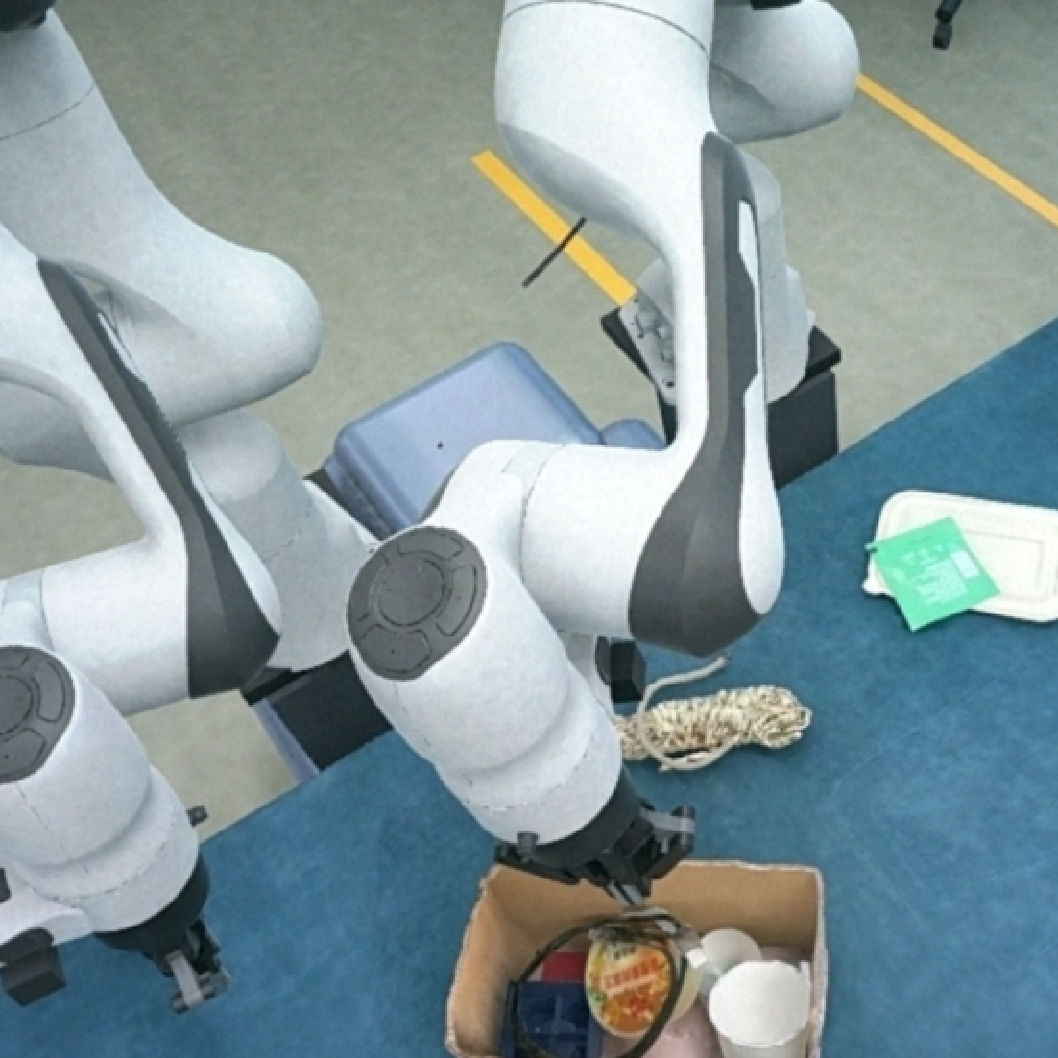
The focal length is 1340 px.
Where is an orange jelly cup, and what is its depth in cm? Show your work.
Position in the image: (621, 995)
Endpoints: (620, 1036), (632, 943)
Apparent span = sqrt((632 - 620)^2 + (1036 - 943)^2) = 94 px
True span ≈ 6.3 cm
Distance from the camera = focal length * true span / apparent span = 1340 * 6.3 / 94 = 89.8 cm
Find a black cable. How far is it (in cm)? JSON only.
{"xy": [680, 939], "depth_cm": 91.9}
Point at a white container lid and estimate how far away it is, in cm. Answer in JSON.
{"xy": [1033, 536], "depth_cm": 123.3}
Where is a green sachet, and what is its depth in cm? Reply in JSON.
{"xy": [939, 580], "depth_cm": 120.0}
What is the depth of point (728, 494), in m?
0.627
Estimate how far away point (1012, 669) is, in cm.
115.6
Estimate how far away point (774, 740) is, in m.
1.113
